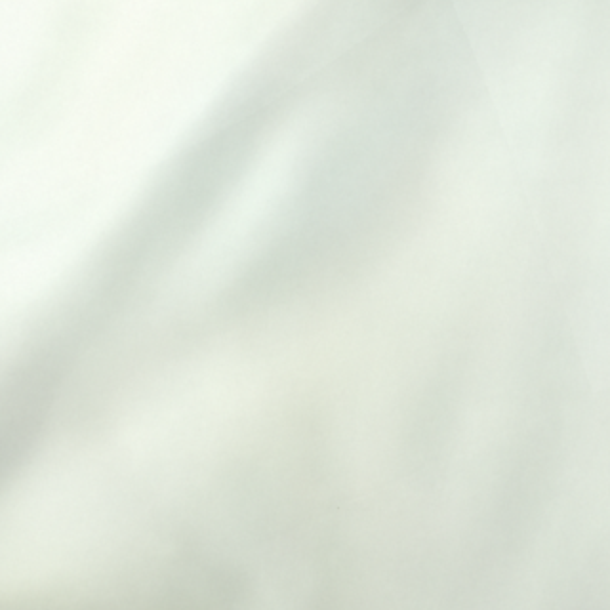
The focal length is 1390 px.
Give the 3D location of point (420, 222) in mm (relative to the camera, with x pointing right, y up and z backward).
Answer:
(16, 11, -190)

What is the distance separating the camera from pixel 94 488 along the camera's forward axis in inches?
7.81

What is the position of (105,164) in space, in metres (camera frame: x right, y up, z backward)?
(-0.033, 0.024, -0.237)

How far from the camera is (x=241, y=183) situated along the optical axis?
21.6cm

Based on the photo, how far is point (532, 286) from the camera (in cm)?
17.9

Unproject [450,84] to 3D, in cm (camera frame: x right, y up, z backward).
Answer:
(2.1, 3.1, -19.6)

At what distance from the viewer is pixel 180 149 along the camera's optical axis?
0.759 ft

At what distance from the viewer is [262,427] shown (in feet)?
0.629

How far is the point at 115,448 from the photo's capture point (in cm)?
20.0

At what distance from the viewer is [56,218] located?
0.234 meters

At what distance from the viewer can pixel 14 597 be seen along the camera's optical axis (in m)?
0.194

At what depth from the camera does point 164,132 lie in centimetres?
23.6
